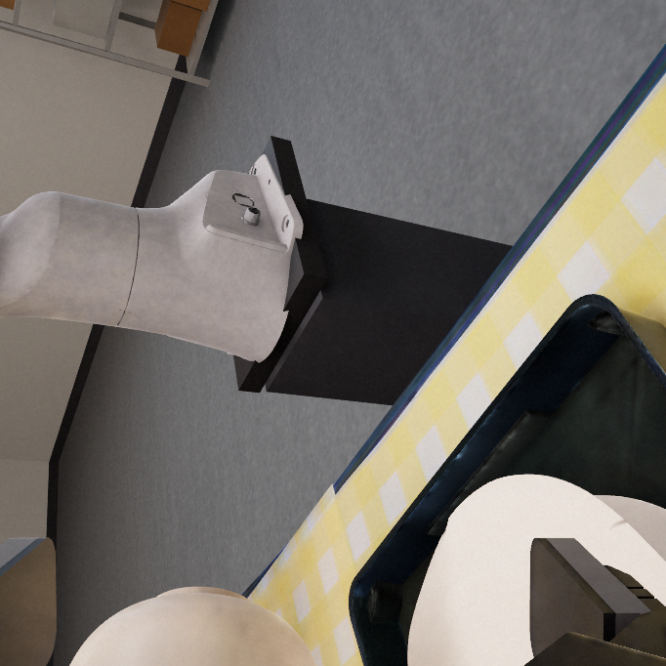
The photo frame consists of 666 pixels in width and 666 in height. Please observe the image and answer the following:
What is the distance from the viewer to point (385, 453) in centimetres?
56.0

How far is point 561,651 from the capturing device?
0.257ft

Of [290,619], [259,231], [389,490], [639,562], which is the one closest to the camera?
[639,562]

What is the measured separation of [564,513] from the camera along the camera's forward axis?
0.306 m

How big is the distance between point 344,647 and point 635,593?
0.497 m

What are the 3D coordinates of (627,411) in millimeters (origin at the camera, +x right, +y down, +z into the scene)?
(136, 36, 363)

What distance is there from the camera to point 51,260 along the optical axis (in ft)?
2.087

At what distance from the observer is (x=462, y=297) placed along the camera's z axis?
788 mm

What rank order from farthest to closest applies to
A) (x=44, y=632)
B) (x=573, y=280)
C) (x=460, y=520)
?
(x=573, y=280) → (x=460, y=520) → (x=44, y=632)

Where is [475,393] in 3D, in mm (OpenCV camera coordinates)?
(86, 36, 476)

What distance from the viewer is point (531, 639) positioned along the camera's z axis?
14.0cm

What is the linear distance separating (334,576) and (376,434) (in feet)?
0.397

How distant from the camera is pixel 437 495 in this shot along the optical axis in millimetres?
443

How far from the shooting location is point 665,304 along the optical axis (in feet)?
1.174

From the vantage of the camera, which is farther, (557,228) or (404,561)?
(404,561)

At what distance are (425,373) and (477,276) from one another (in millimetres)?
322

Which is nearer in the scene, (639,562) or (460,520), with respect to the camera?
(639,562)

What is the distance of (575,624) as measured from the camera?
0.115m

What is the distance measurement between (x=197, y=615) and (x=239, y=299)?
0.426m

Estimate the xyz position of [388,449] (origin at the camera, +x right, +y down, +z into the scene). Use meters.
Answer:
(0.039, 0.083, 0.557)

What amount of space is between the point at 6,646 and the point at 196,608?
0.195 metres

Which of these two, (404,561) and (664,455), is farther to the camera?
(404,561)

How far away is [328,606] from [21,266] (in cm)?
36.7
